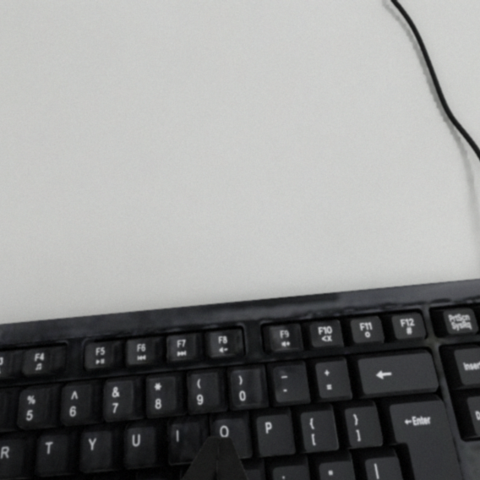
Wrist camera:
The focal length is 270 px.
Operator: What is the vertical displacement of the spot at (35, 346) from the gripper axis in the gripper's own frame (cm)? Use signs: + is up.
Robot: +1.7
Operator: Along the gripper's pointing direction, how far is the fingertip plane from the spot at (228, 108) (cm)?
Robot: 11.8
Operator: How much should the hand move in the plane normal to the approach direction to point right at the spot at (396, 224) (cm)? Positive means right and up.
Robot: (+10.4, +7.8)
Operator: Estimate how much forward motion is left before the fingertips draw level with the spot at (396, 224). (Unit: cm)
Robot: 7.7
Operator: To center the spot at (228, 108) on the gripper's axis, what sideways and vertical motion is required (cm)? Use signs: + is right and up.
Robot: (-0.1, +16.0)
